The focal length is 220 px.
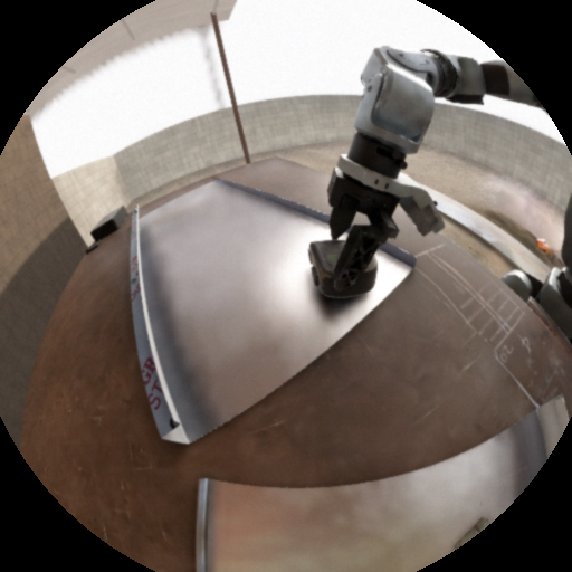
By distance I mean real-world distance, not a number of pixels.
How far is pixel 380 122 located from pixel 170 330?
12.60 inches

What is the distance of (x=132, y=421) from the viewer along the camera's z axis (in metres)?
0.167

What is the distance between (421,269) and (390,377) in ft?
0.541

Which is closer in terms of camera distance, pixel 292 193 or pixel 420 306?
pixel 420 306

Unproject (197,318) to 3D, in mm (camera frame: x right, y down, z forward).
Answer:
(-114, 42, 260)

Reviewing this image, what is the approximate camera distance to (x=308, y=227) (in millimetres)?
371

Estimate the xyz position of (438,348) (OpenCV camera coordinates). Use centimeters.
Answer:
(15.8, 6.4, 17.9)

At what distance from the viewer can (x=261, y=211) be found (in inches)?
17.74

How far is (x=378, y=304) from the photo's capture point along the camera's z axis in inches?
9.21

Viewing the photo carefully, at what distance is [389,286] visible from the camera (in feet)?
0.808

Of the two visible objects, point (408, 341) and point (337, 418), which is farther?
point (408, 341)

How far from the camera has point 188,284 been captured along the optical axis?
0.314m

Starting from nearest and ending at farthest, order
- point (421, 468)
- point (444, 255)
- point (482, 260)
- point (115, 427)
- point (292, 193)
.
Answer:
point (421, 468) < point (115, 427) < point (444, 255) < point (292, 193) < point (482, 260)

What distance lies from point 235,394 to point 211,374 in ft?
0.118

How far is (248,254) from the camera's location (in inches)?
13.45

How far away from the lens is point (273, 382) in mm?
189

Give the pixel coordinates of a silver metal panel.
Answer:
(201, 284)

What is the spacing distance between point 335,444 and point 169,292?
1.005 feet
